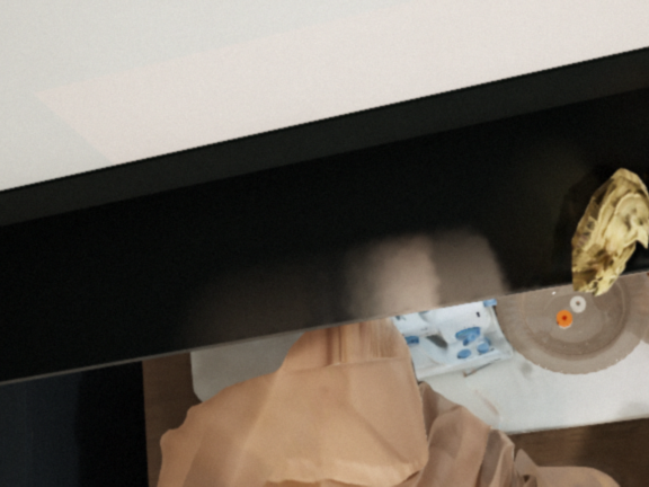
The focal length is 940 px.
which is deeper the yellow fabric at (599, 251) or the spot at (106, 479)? The spot at (106, 479) is farther.
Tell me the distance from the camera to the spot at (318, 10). Its depth is about 0.93 m.
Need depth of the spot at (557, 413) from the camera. Close to 1.31 m.
